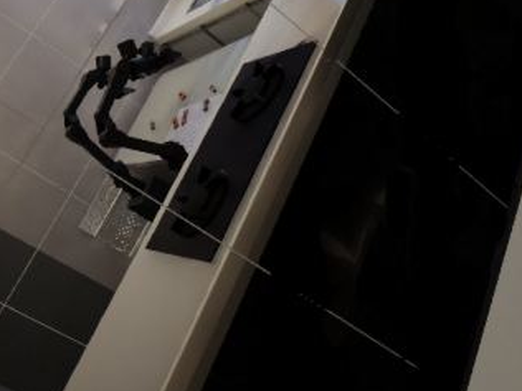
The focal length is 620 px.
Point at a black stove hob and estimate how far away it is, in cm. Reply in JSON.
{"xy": [246, 96], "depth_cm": 191.5}
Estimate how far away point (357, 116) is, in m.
1.71
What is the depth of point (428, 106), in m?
1.86
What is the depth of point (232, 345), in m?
2.03
